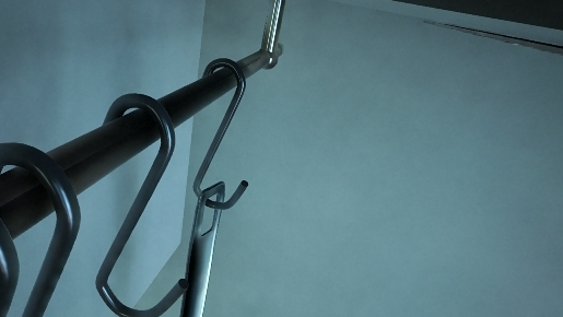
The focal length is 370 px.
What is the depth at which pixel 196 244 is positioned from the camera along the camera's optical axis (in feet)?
0.603

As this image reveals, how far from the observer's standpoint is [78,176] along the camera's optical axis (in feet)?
0.210

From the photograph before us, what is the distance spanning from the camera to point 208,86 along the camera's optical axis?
0.416ft

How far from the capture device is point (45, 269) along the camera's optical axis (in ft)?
0.202

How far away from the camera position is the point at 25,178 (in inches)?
2.17

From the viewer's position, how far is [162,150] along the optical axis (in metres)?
0.091

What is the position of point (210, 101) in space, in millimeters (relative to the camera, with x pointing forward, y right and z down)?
(128, -25, -20)

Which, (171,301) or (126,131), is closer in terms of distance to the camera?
(126,131)

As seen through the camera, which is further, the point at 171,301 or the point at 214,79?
the point at 214,79

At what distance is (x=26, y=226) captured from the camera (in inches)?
2.13

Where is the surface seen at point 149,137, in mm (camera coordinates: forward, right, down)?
(88, -32, -5)

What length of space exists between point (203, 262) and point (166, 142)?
0.123 metres

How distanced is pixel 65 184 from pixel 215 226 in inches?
5.65

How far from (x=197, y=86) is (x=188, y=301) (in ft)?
0.430

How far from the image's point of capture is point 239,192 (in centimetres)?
16.5

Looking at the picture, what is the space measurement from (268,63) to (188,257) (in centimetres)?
12.0

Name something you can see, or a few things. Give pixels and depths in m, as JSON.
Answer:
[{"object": "wire hook", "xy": [239, 87], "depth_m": 0.152}, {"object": "empty hook", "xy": [131, 219], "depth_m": 0.100}, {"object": "hanging kitchen utensil", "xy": [199, 263], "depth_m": 0.193}]

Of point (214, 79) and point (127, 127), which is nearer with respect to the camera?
point (127, 127)
